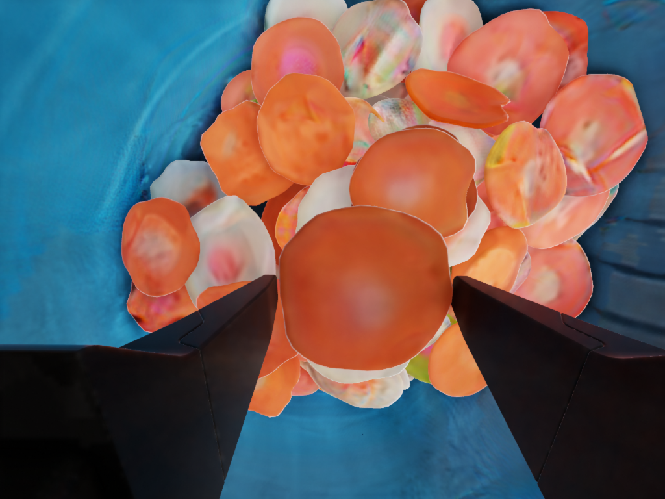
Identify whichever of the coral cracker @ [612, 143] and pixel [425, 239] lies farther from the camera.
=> It would be the coral cracker @ [612, 143].
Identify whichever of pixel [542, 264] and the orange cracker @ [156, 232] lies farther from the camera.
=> It would be pixel [542, 264].
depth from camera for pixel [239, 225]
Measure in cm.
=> Around 17 centimeters.
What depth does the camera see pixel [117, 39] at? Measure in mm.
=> Somewhere near 150 millimeters.
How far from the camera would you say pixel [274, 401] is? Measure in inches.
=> 8 inches.
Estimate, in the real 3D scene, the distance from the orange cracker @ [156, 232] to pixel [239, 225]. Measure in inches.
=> About 2 inches apart.
